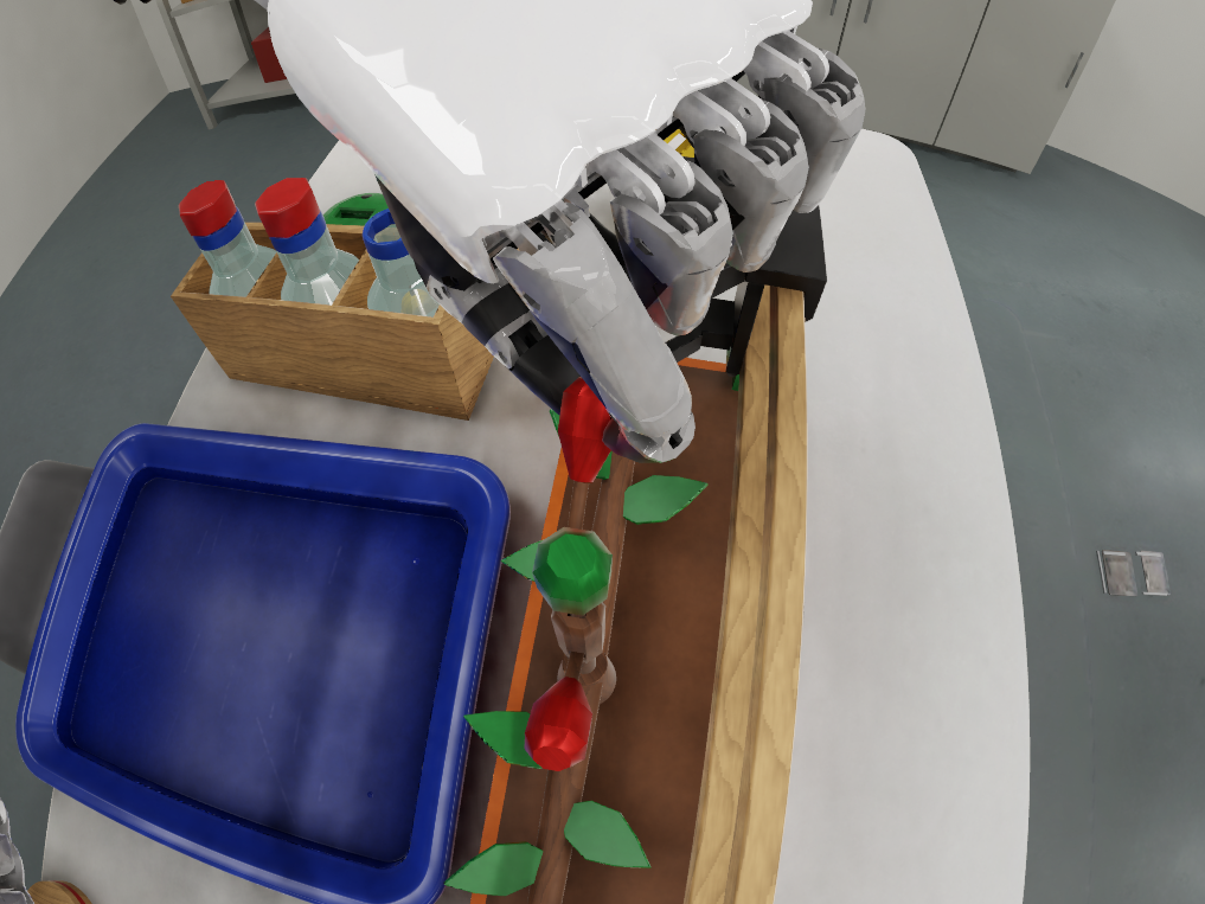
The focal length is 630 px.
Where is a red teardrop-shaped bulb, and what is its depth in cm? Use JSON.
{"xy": [566, 733], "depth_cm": 13.8}
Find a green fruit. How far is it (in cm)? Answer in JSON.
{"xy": [572, 564], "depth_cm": 11.9}
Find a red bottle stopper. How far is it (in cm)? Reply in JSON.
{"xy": [216, 202], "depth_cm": 25.9}
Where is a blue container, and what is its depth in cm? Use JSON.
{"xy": [290, 611], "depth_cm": 29.8}
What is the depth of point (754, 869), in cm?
10.0
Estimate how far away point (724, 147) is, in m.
0.092
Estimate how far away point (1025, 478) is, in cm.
117.5
